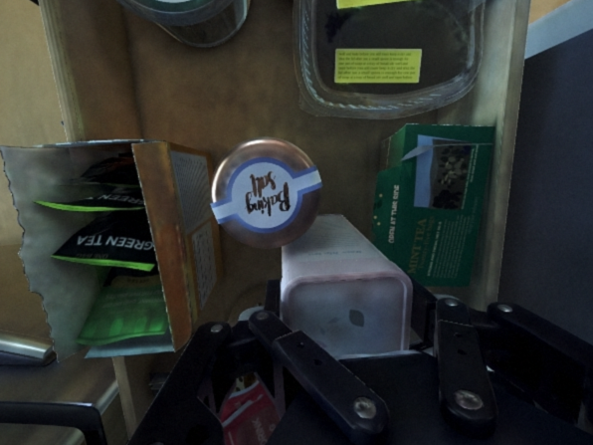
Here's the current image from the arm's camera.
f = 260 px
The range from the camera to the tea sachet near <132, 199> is 6.6 in.
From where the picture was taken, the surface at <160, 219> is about 6.2 in away.
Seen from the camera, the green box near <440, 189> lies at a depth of 8.1 in.
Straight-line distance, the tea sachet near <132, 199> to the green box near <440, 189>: 8.6 in.
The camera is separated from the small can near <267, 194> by 5.8 in.
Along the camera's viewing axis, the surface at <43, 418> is 9.5 in out.
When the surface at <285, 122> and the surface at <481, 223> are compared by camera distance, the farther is the surface at <285, 122>.
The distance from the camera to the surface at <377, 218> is 8.1 in.
